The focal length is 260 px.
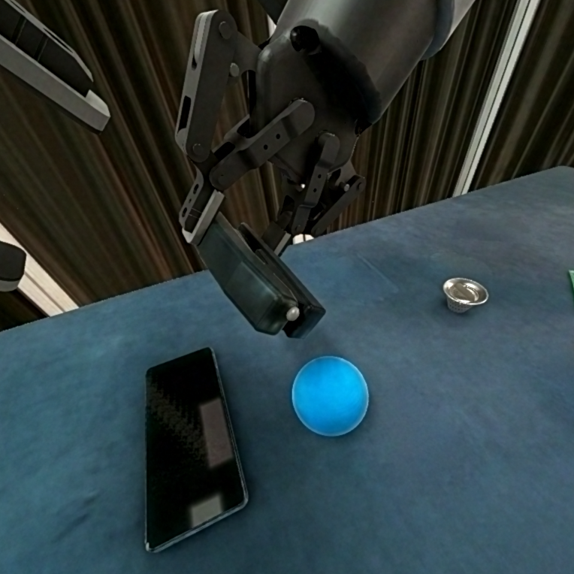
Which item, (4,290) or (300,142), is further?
(300,142)

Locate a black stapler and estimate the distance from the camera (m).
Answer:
(285,306), 0.130 m

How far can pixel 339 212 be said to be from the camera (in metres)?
0.21

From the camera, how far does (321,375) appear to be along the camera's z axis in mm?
190

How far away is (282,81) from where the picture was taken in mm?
146

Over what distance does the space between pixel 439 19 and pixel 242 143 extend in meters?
0.12

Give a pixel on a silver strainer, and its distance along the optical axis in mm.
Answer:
[461,289], 297 mm

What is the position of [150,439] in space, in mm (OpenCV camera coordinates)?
(-119, 136, 219)

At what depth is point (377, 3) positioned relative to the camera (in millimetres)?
127

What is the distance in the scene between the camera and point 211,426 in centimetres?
22.2

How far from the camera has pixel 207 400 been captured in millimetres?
241

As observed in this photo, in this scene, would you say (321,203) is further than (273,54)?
Yes

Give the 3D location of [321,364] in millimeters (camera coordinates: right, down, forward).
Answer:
(28, 64, 201)

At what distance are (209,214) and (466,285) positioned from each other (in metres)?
0.30

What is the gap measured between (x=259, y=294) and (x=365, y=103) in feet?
0.40

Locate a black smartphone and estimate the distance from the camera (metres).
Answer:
(176,488), 0.188 metres

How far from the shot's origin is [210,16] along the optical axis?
0.399ft

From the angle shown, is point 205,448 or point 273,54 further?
point 205,448

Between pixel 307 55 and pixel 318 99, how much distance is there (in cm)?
2.0

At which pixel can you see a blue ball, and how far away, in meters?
(331, 408), 0.178 meters

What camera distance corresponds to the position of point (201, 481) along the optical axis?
7.44 inches
